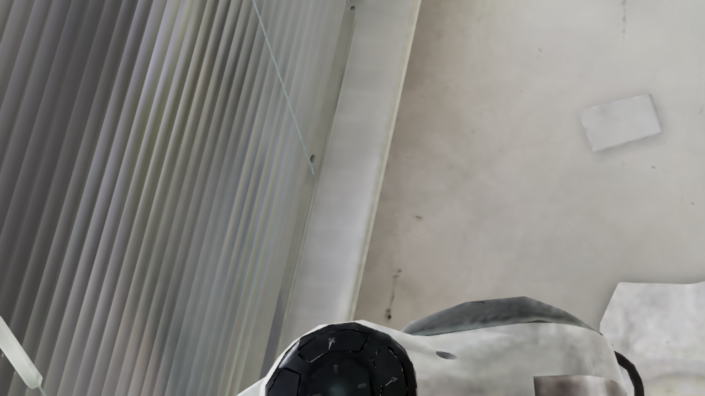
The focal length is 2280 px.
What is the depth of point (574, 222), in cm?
153.6
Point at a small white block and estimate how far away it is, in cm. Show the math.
Location: (613, 127)
Edges: (585, 132), (657, 111)
Apparent size = sqrt((657 - 585)^2 + (132 - 111)^2) = 75 px
Actual size ≈ 5.1 cm
Distance from the camera = focal length * actual size / apparent size = 2280 * 5.1 / 75 = 155.0 cm
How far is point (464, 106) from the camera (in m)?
1.595
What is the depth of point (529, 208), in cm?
154.6
